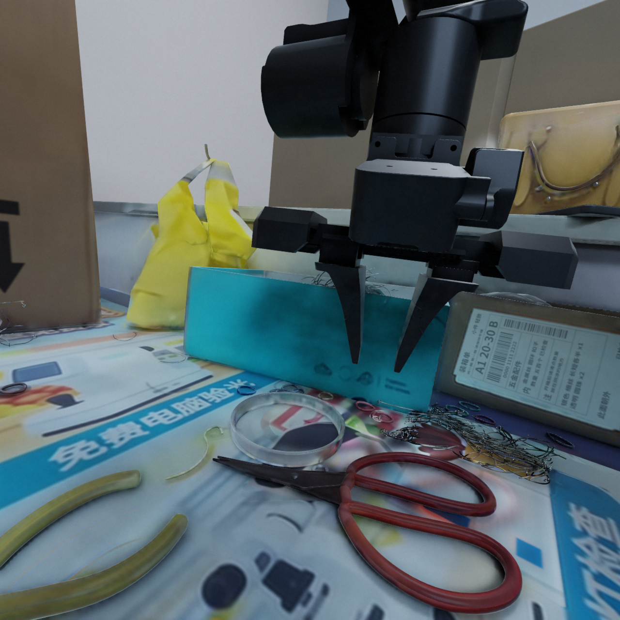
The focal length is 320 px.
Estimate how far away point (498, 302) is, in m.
0.319
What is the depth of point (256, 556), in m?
0.144
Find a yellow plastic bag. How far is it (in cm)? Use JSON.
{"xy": [165, 276], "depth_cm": 45.6}
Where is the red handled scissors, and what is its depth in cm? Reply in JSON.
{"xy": [501, 596], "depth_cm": 13.1}
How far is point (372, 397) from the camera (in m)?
0.299
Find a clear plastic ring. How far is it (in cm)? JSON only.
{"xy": [297, 433], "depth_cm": 23.8}
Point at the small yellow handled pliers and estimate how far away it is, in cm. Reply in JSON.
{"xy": [109, 578], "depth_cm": 12.0}
